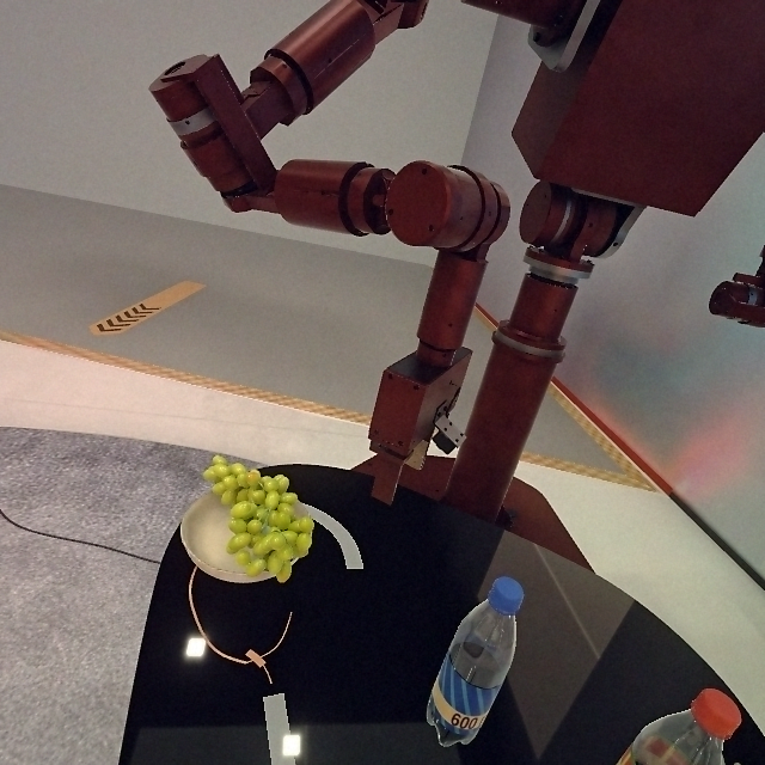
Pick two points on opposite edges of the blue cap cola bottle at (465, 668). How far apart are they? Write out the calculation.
True span ~ 6.3 cm
Endpoints: (444, 659), (501, 684)
Span in pixels = sqrt((501 - 444)**2 + (684 - 659)**2) = 62 px
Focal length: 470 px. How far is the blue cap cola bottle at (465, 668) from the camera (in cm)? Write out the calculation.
Depth = focal length * true span / span in pixels = 470 * 6.3 / 62 = 47.8 cm
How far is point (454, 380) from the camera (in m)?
0.501
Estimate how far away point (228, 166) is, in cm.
49.4
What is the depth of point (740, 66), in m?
0.600
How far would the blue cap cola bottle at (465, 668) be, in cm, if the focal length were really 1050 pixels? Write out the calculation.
Depth = focal length * true span / span in pixels = 1050 * 6.3 / 62 = 106.7 cm
